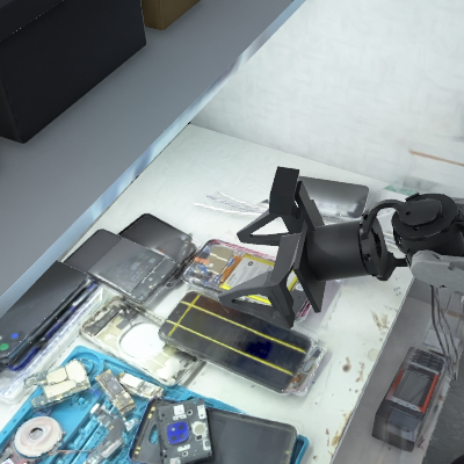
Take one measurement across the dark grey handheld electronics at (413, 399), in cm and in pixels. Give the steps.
Physical size ~ 6.6 cm
Edges: (388, 389), (431, 407)
Size in the image = sqrt((431 - 388)**2 + (407 - 389)**2) = 47 px
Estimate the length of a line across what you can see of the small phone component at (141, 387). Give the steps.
Physical size ~ 5.2 cm
Edges: (119, 378), (159, 395)
Size in the image = sqrt((159 - 119)**2 + (395 - 378)**2) = 43 px
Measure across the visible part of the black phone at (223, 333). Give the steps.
Physical size ~ 17.4 cm
Edges: (171, 311), (301, 368)
Size in the image = sqrt((301 - 171)**2 + (368 - 311)**2) = 142 px
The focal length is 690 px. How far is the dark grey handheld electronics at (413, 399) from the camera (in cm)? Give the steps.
Depth = focal length * physical size / size in the image = 690 * 6.6 / 47 = 96.9 cm
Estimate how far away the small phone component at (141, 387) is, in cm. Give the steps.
Depth = focal length * physical size / size in the image = 690 * 5.2 / 43 = 83.4 cm
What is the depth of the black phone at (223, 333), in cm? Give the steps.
Depth = focal length * physical size / size in the image = 690 * 17.4 / 142 = 84.5 cm
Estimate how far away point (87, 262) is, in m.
0.910
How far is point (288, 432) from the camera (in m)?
0.760
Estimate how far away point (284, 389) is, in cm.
78.7
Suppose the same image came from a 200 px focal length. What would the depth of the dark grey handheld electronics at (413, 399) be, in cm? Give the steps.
Depth = focal length * physical size / size in the image = 200 * 6.6 / 47 = 28.1 cm
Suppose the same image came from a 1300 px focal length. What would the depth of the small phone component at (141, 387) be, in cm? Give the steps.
Depth = focal length * physical size / size in the image = 1300 * 5.2 / 43 = 157.2 cm
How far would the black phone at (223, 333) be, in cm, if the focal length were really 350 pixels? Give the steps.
Depth = focal length * physical size / size in the image = 350 * 17.4 / 142 = 42.9 cm
